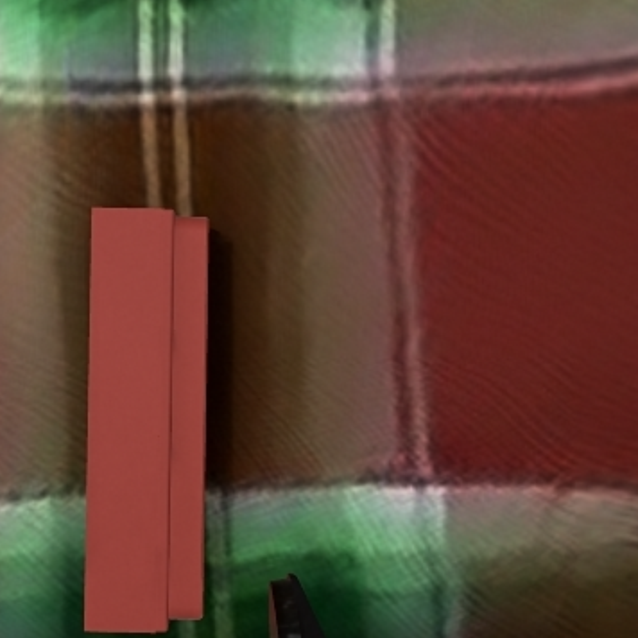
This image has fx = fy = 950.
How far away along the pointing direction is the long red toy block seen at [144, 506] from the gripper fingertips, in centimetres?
2.1 cm

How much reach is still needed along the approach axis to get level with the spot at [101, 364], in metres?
0.032 m

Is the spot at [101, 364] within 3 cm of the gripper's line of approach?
yes

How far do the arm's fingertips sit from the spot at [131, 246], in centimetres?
5.0 cm

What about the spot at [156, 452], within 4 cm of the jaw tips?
yes

